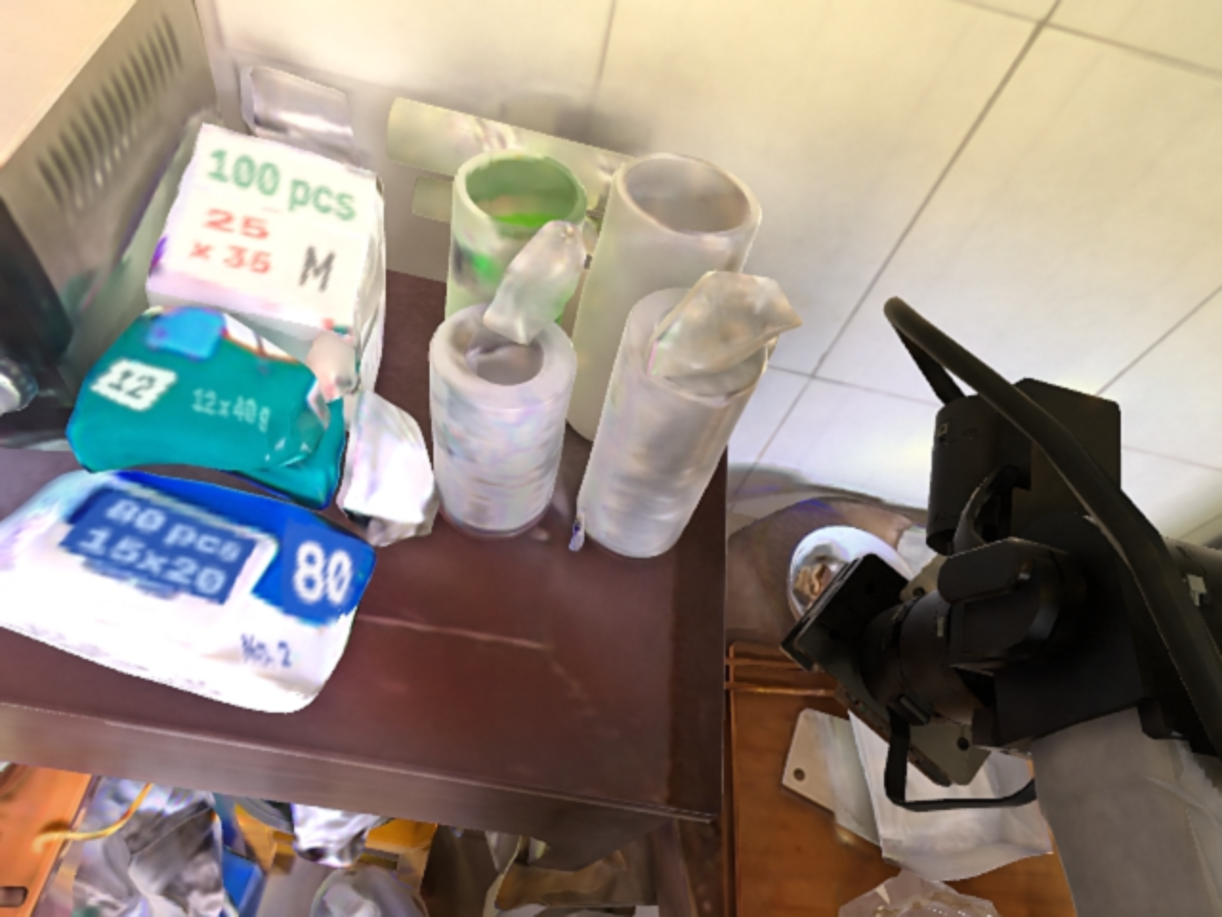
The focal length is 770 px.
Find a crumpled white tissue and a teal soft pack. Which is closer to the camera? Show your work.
Crumpled white tissue: pixel (394, 491), depth ≈ 43.0 cm
Teal soft pack: pixel (147, 394), depth ≈ 37.6 cm
Compare the depths: 37.6 < 43.0
Answer: teal soft pack
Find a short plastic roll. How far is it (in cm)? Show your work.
Location: (506, 398)
Edges: (430, 372), (572, 384)
Size in the image = sqrt((572 - 430)^2 + (384 - 372)^2) = 143 px
Physical size ≈ 7.0 cm
Distance = focal length * physical size / size in the image = 770 * 7.0 / 143 = 37.7 cm
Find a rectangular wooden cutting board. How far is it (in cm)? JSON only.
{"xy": [778, 833], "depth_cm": 61.6}
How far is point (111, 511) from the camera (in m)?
0.371
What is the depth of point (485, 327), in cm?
39.4
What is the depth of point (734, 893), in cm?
59.6
